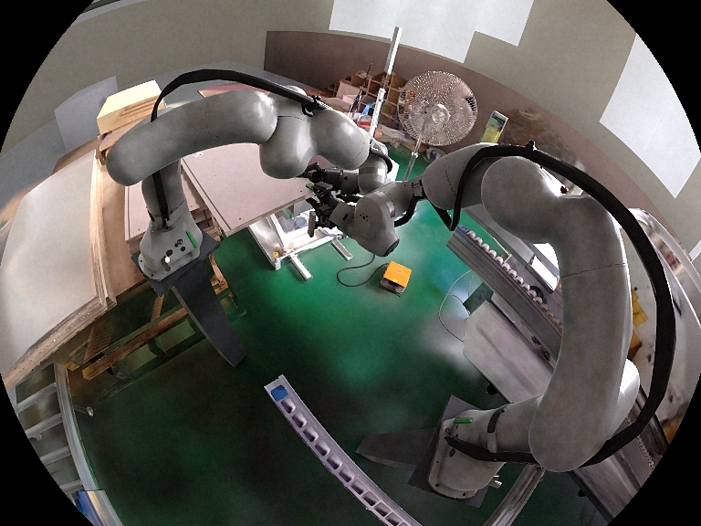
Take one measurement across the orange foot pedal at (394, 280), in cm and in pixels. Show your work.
Actual size: about 21.6 cm
Endpoints: (389, 292), (401, 265)
Size in the image = sqrt((401 - 389)^2 + (292 - 265)^2) = 30 px
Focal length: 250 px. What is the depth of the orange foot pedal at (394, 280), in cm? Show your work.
Distance = focal length * actual size / size in the image = 250 * 21.6 / 30 = 180.0 cm
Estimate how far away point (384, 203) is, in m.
0.60
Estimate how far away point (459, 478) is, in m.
0.34
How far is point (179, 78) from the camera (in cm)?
29.8
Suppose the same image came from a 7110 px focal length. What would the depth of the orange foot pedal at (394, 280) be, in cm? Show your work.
Distance = focal length * actual size / size in the image = 7110 * 21.6 / 30 = 5119.2 cm
